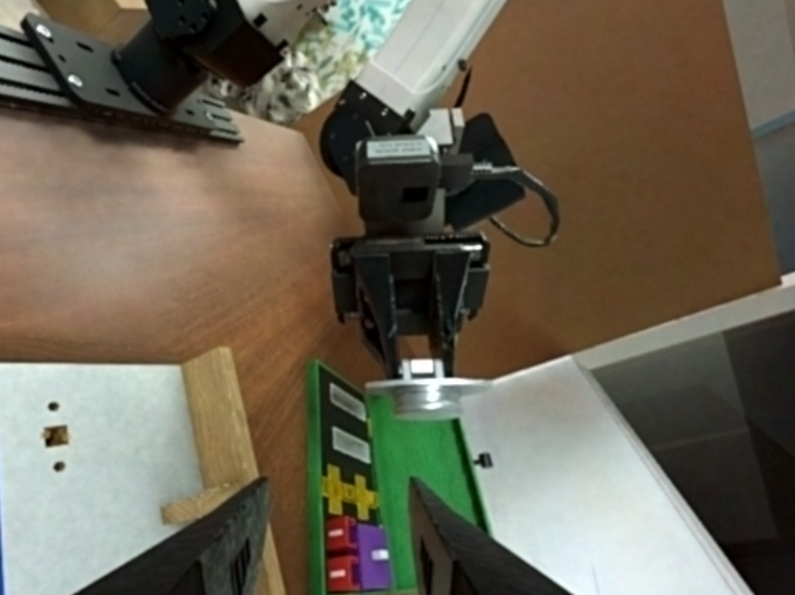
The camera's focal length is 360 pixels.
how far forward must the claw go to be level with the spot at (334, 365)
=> approx. 16.6 inches
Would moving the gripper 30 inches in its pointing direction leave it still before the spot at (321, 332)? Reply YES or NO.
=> NO
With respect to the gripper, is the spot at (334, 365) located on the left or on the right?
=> left
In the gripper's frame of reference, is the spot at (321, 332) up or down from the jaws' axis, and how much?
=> down: 2.2 inches
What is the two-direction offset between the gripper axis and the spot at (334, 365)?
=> left: 1.0 inches, down: 4.1 inches
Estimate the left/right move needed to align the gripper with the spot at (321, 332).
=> left: 1.8 inches
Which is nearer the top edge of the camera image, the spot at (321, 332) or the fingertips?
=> the spot at (321, 332)
